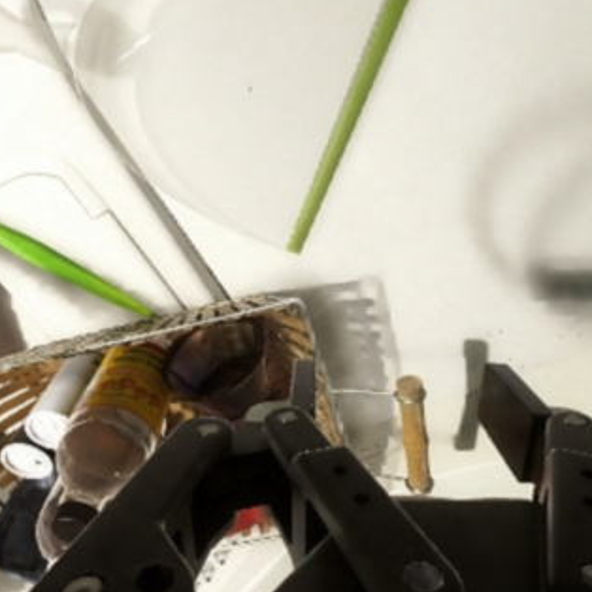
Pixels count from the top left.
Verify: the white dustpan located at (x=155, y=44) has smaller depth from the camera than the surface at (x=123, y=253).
Yes
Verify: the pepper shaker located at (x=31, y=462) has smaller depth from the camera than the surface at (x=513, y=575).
No
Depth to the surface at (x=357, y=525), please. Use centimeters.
Looks like 7.5 cm.
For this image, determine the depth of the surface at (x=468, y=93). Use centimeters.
36.5 cm or so.
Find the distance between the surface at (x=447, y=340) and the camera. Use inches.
Approximately 18.4 in.
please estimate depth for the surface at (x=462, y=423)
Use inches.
The surface at (x=462, y=423) sits about 19.1 in away.
